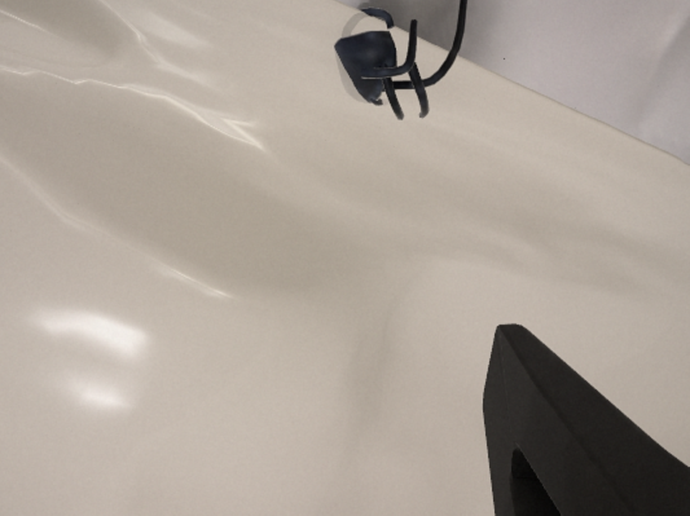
end effector approach offset of the spot at pixel <460, 25>: 0.134 metres
the spot at pixel <414, 71> distance from fingertips: 0.132 metres
the spot at pixel <460, 25> left or right of hand: right
distance, fingertips to the spot at pixel <373, 38>: 0.131 metres
